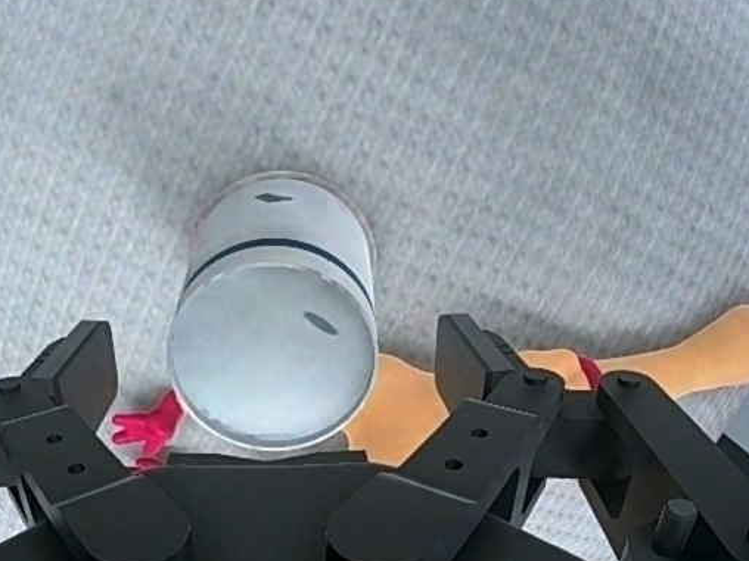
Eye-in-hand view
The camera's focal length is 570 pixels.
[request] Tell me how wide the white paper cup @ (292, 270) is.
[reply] 4.7 cm
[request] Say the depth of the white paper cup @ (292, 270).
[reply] 13.2 cm
